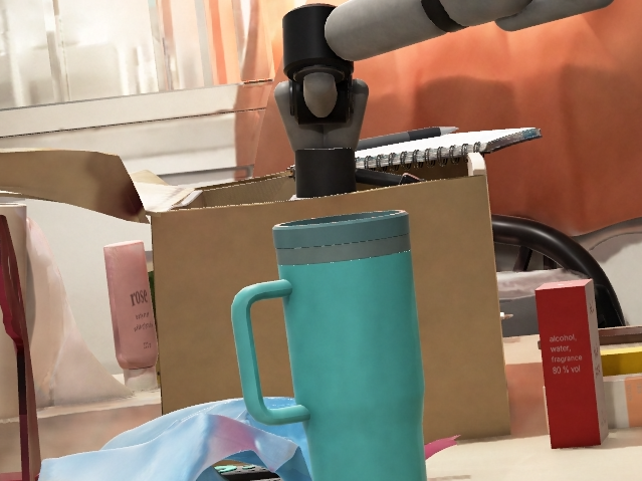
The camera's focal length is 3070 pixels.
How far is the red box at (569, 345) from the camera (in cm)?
258.9
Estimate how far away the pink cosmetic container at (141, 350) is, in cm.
345.7
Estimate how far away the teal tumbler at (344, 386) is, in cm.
215.4
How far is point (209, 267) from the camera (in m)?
2.71
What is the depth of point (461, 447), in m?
2.68
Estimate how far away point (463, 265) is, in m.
2.71
